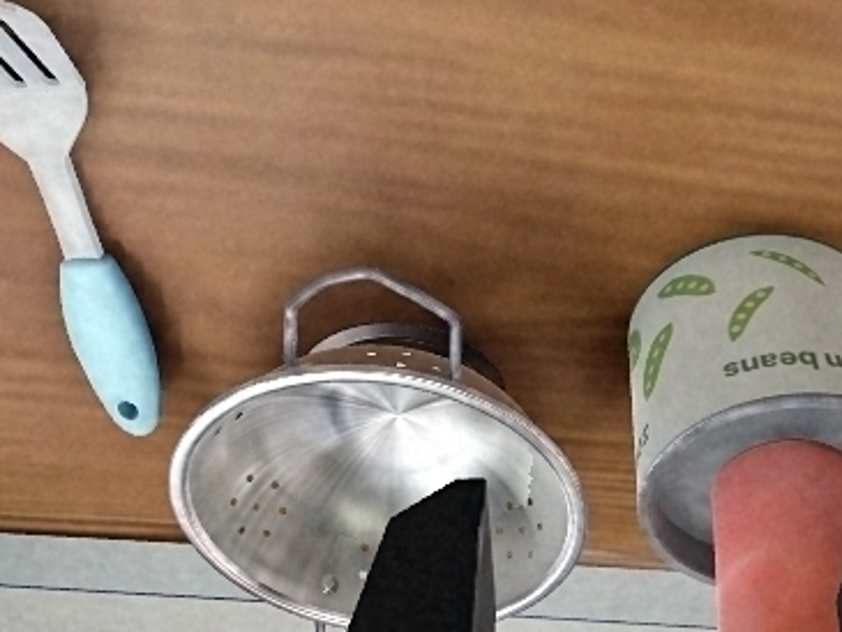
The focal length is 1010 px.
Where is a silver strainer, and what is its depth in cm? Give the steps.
Pixel: (388, 414)
Edges: (288, 611), (490, 359)
Apparent size = √((490 - 288)² + (611 - 359)²) = 323 px
True size ≈ 8.5 cm
Distance from the camera = focal length × true size / apparent size = 1010 × 8.5 / 323 = 26.6 cm
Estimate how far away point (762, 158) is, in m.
0.226
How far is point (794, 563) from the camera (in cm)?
18.8
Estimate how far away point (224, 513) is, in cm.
25.5
